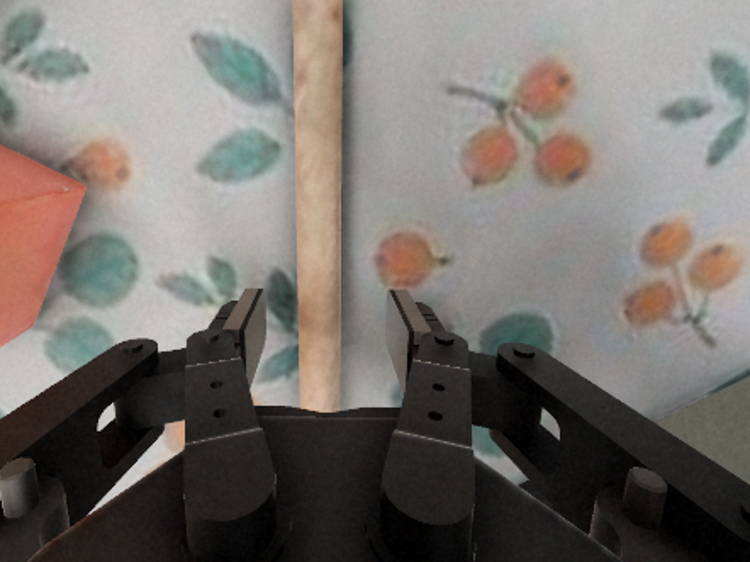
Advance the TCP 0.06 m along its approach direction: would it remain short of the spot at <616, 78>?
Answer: No.
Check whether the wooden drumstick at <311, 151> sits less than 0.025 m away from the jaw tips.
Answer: No.
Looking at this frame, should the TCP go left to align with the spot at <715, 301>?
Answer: No.
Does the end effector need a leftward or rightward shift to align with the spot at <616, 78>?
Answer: Right.
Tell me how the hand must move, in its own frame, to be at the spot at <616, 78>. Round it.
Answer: Right: 11 cm, then up: 9 cm, then forward: 2 cm.
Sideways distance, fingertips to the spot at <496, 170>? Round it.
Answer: Right: 7 cm.
